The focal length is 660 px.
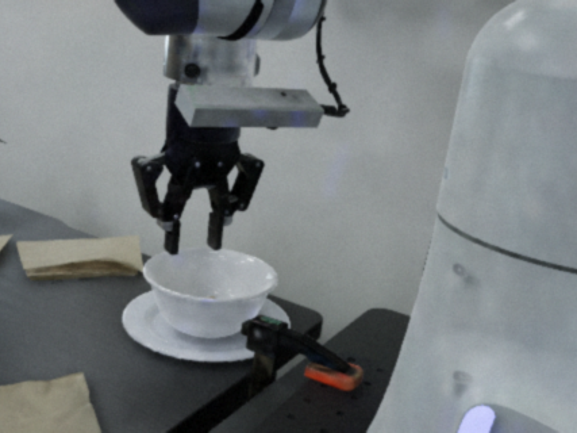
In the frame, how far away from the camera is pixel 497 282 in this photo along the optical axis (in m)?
0.254

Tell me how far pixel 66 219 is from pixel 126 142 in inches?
8.30

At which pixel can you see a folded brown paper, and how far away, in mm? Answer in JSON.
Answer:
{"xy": [127, 251], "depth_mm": 887}

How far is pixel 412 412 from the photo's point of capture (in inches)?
11.36

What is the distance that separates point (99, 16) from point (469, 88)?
0.902 meters

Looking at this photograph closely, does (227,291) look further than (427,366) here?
Yes

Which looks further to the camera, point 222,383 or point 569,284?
point 222,383

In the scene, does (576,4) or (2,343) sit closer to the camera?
(576,4)

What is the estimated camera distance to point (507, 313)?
25.3cm

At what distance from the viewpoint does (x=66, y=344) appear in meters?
0.673

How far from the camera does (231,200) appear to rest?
0.706 meters

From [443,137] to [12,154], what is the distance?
2.650 feet

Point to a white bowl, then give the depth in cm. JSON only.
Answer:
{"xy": [218, 276], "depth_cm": 78.3}

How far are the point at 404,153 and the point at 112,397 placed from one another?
0.457 meters

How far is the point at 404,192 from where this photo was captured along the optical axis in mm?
842

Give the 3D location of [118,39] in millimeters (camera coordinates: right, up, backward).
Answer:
(-267, 276, -1033)

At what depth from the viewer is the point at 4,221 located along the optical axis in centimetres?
99.2

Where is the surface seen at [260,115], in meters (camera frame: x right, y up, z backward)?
(-0.025, 0.088, -0.576)

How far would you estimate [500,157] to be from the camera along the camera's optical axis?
0.247m
